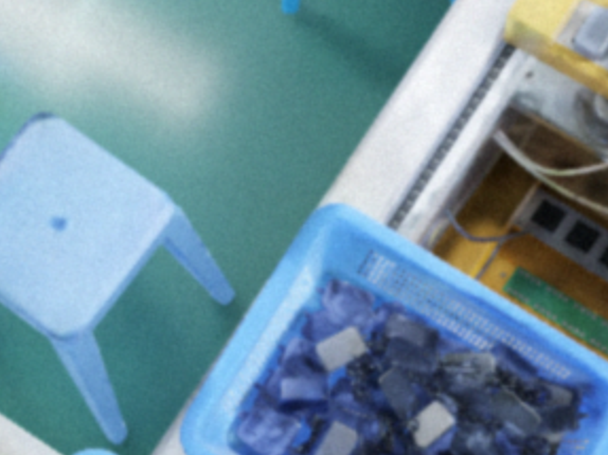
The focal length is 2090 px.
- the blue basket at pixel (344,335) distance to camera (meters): 2.39
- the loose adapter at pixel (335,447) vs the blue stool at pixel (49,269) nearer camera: loose adapter
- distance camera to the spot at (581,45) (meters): 2.56
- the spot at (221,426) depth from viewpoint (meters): 2.39
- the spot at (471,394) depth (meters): 2.36
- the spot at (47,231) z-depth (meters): 2.86
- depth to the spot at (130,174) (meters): 2.88
